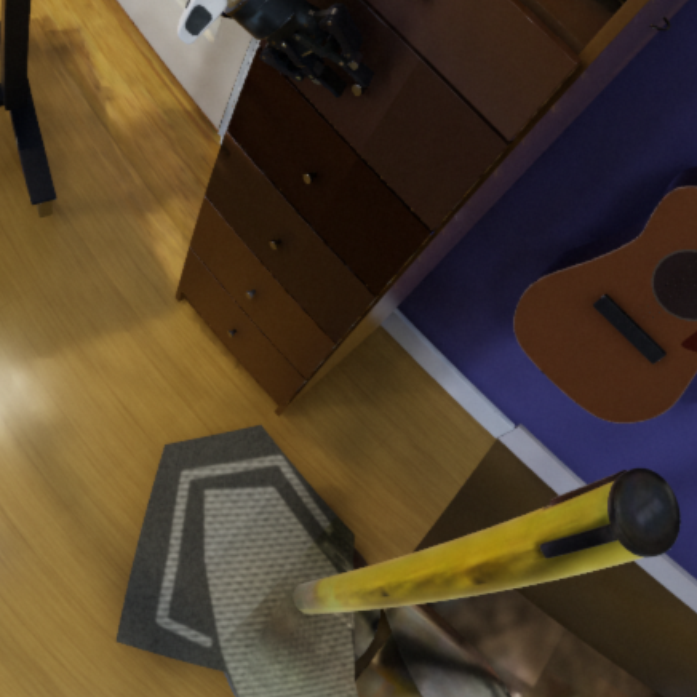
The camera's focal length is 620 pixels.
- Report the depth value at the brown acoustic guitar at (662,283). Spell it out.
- Three feet.
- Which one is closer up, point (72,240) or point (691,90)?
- Point (691,90).
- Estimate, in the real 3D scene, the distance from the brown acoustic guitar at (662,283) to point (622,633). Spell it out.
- Four feet.
